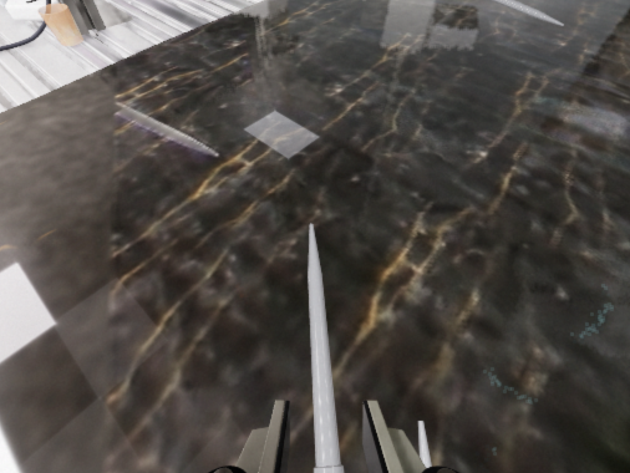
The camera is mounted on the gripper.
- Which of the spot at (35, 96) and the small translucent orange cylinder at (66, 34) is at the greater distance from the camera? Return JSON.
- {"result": "small translucent orange cylinder at (66, 34)"}
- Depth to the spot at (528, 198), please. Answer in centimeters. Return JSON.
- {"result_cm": 21.8}
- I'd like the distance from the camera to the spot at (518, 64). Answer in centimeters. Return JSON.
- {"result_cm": 33.0}
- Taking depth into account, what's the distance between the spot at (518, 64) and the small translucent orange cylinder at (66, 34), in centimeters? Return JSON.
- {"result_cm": 50.2}
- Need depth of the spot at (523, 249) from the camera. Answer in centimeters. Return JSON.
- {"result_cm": 19.3}
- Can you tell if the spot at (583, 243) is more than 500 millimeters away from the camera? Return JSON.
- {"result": false}
